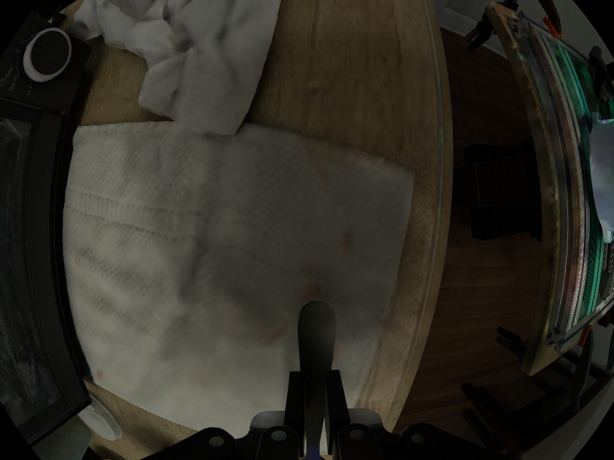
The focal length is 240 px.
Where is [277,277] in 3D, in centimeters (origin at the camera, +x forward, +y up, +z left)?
(14.8, -3.0, 1.8)

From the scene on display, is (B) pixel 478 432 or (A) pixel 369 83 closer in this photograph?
(A) pixel 369 83

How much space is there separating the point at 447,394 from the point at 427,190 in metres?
1.711

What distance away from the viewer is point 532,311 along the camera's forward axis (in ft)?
3.649

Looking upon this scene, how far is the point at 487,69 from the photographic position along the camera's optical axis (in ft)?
3.210

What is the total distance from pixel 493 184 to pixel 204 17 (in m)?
0.466

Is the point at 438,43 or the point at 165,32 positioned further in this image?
the point at 438,43

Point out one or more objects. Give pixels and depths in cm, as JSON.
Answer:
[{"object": "dark wooden furniture", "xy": [501, 423], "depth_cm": 68.8}]

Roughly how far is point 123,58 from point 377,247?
0.876 ft

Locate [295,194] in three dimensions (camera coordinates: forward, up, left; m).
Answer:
(0.144, 0.021, 0.007)

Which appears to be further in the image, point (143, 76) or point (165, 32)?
point (143, 76)

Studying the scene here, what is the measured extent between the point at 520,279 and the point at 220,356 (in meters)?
1.710

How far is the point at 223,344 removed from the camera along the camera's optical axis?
5.98 inches

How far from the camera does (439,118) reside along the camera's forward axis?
0.143 m

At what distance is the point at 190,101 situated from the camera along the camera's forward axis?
0.128m

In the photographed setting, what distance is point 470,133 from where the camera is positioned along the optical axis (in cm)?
101.5

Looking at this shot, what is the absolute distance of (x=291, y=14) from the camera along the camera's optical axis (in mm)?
134

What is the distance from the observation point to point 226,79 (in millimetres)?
135
